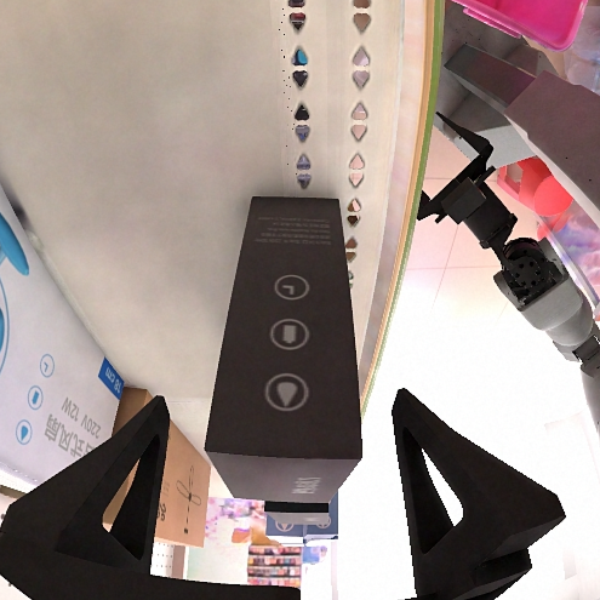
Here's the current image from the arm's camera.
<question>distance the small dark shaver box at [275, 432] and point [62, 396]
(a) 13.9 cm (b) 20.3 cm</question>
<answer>(b) 20.3 cm</answer>
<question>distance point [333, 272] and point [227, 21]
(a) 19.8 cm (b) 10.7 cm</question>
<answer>(b) 10.7 cm</answer>
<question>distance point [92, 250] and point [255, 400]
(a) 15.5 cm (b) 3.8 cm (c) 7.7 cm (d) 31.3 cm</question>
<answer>(a) 15.5 cm</answer>
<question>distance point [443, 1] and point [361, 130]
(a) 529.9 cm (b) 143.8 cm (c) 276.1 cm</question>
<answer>(b) 143.8 cm</answer>
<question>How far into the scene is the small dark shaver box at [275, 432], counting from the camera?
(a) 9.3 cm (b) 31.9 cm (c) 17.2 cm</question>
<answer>(a) 9.3 cm</answer>
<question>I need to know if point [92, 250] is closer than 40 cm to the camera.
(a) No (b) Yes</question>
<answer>(b) Yes</answer>
